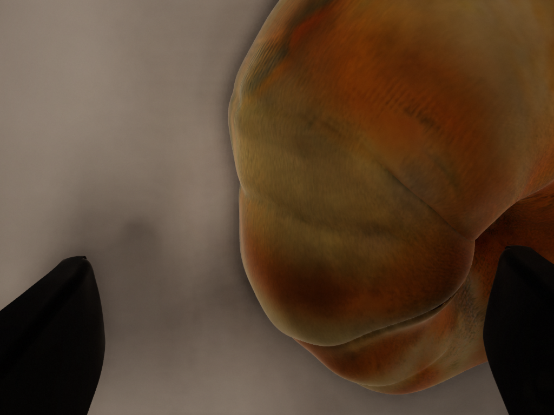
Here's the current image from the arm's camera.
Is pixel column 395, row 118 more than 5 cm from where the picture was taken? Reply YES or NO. YES
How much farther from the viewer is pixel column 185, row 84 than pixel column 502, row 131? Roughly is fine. 4 cm
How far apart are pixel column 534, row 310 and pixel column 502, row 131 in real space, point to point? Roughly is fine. 3 cm
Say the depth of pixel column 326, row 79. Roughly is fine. 10 cm
